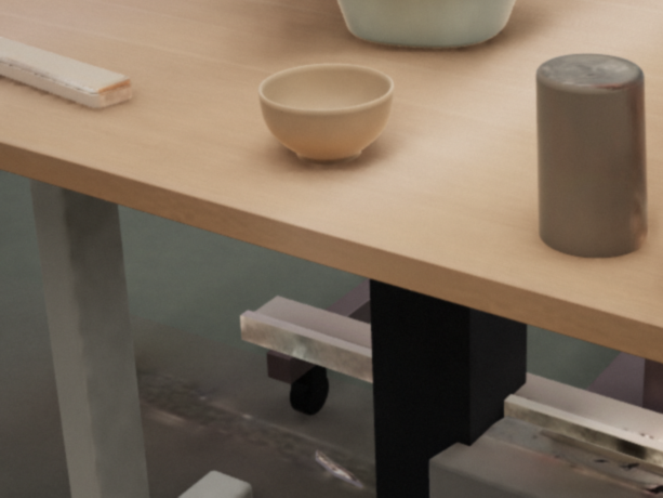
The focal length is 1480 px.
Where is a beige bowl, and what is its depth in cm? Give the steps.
Pixel: (310, 113)
Opposite edges: (261, 114), (390, 114)
Size in the image = 390 - 261 = 129 px
True size ≈ 9.3 cm
Distance from the camera = focal length × true size / size in the image = 1480 × 9.3 / 129 = 106.7 cm
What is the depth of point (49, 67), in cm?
124.4
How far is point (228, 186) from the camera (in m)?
1.06
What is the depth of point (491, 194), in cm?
104.1
